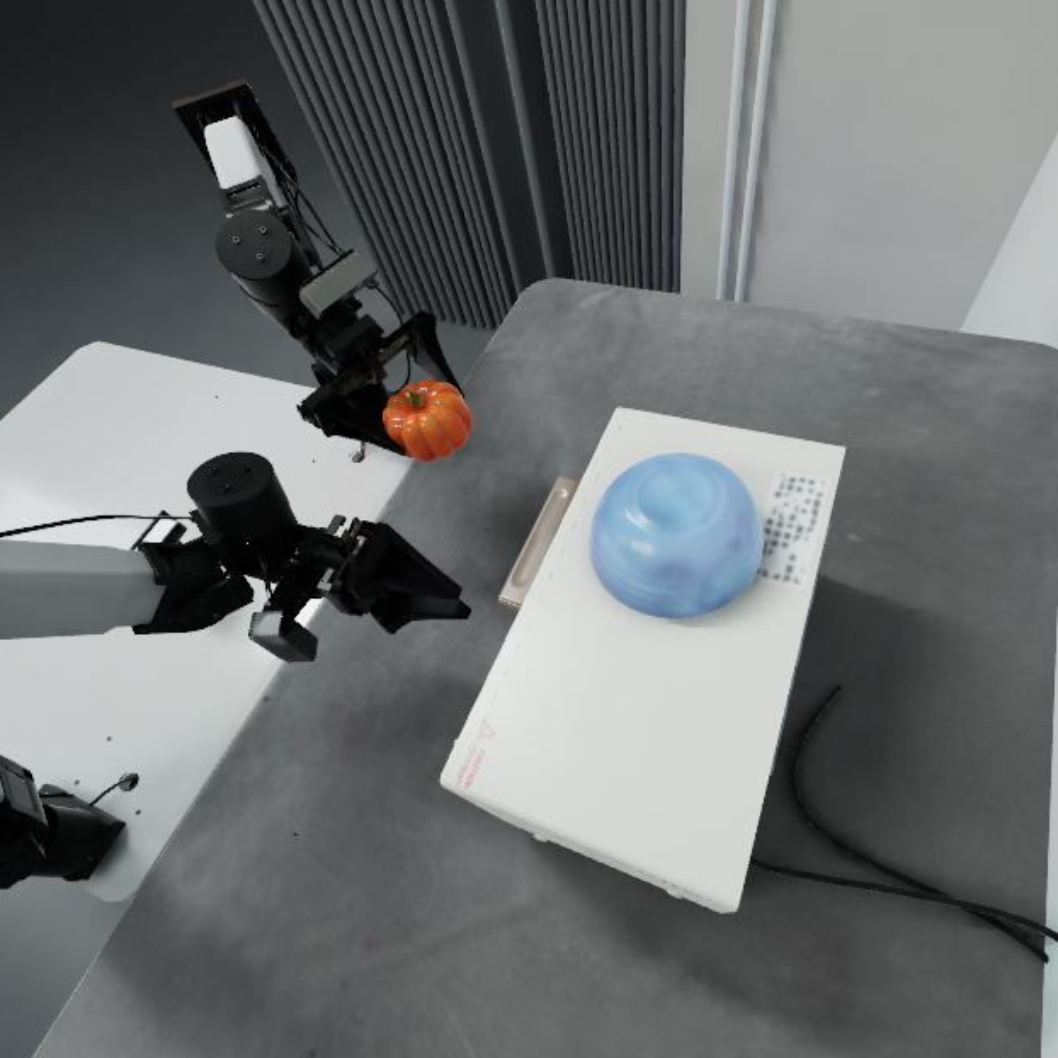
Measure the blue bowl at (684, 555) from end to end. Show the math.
Actual size ≈ 12.5 cm
Edge pixels: (588, 535), (763, 535)
Apparent size = 763 - 588 = 175 px
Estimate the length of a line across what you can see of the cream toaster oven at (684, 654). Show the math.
Actual size ≈ 21.8 cm
Edge pixels: (508, 609), (794, 683)
Apparent size = sqrt((794 - 508)^2 + (683 - 609)^2) = 295 px
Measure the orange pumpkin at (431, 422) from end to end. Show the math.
Actual size ≈ 7.3 cm
Edge pixels: (403, 388), (454, 450)
Apparent size = sqrt((454 - 403)^2 + (450 - 388)^2) = 80 px
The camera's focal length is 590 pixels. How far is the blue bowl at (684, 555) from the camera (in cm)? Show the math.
Depth = focal length * actual size / apparent size = 590 * 12.5 / 175 = 42.1 cm
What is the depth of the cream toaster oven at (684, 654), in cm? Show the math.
Depth = focal length * actual size / apparent size = 590 * 21.8 / 295 = 43.6 cm
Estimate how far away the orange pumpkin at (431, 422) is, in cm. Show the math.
Depth = focal length * actual size / apparent size = 590 * 7.3 / 80 = 53.8 cm
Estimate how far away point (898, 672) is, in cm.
58.5
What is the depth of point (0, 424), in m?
0.95
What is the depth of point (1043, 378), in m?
0.74
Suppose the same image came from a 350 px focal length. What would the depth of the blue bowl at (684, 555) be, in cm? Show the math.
Depth = focal length * actual size / apparent size = 350 * 12.5 / 175 = 25.0 cm
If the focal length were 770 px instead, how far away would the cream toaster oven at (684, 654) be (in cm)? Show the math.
Depth = focal length * actual size / apparent size = 770 * 21.8 / 295 = 56.9 cm
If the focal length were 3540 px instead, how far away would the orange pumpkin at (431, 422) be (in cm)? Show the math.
Depth = focal length * actual size / apparent size = 3540 * 7.3 / 80 = 323.0 cm
